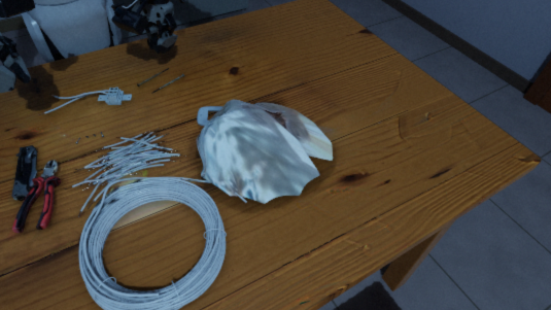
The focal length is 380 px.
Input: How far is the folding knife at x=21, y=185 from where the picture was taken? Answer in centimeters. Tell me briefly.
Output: It's 73.6 centimetres away.
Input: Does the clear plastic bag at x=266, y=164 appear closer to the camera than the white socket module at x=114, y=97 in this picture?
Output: yes
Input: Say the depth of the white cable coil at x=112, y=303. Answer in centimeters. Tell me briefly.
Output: Roughly 59.5 centimetres from the viewpoint.
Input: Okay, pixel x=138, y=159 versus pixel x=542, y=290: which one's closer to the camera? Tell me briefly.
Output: That would be pixel x=138, y=159.
